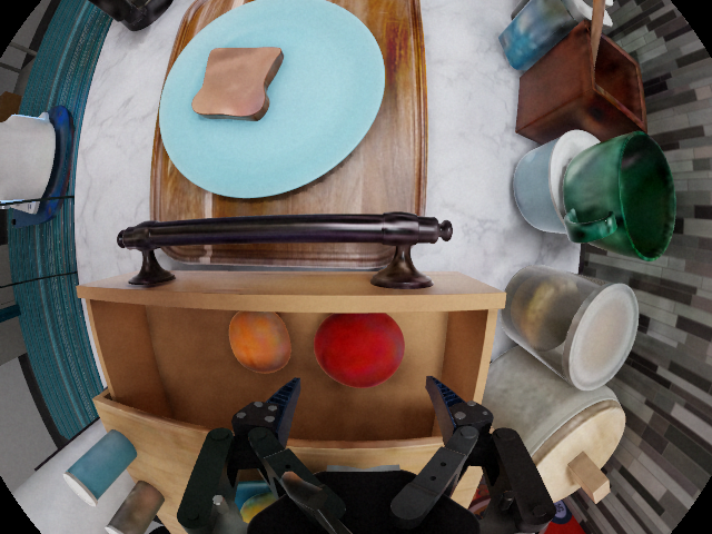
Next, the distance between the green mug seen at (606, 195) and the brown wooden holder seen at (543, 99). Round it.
~0.14 m.
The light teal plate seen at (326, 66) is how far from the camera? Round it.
~0.25 m.
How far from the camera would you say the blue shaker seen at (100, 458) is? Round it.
~0.15 m.
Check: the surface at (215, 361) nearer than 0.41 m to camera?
Yes.
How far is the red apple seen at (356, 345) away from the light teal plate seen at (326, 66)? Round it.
~0.28 m.
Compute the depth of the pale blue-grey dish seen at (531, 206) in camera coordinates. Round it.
~0.26 m.
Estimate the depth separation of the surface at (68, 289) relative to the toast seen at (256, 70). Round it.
~0.08 m.
